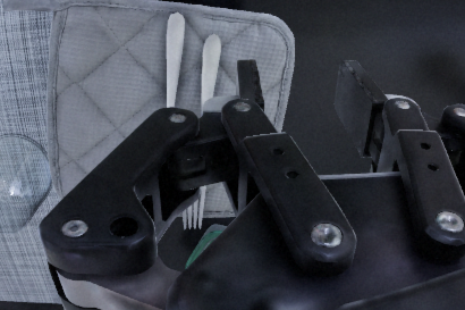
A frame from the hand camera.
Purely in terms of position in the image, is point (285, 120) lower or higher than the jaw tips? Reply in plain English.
Point (285, 120) is lower in the image.
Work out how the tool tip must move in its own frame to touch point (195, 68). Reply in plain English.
The hand-frame displacement from the fingertips to point (195, 68) is 48 mm to the left, 70 mm down and 182 mm forward.
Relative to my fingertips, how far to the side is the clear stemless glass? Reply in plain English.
To be in line with the clear stemless glass, the fingertips should slide 235 mm to the left.
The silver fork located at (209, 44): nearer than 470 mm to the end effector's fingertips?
Yes.
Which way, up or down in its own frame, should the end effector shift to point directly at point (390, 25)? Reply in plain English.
For pointing at point (390, 25), the required vertical shift in the tool frame is down.
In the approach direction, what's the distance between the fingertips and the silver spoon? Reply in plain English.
Looking down the gripper's axis, the fingertips are behind the silver spoon by 171 mm.
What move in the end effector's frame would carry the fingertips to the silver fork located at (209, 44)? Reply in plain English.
In the tool frame, the offset from the fingertips to the silver fork located at (209, 44) is 36 mm to the left, 49 mm down and 181 mm forward.
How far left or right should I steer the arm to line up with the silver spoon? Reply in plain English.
Measured left/right from the fingertips, the silver spoon sits 65 mm to the left.
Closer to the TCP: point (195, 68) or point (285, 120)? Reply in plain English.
Between point (285, 120) and point (195, 68), the end-of-arm tool is nearest to point (195, 68).
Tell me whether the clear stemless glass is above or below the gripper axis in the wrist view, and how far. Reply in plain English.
Relative to where the jaws point in the wrist view, the clear stemless glass is 169 mm down.
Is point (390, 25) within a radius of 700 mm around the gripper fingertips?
Yes.
